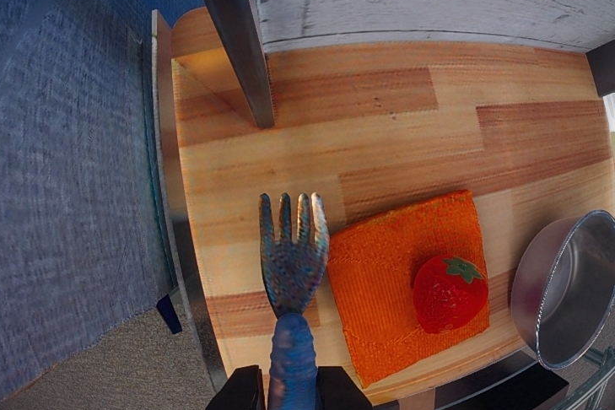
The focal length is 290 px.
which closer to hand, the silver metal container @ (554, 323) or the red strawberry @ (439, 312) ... The red strawberry.
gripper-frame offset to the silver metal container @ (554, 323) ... 0.221 m to the right; 0.027 m down; 0.051 m forward.
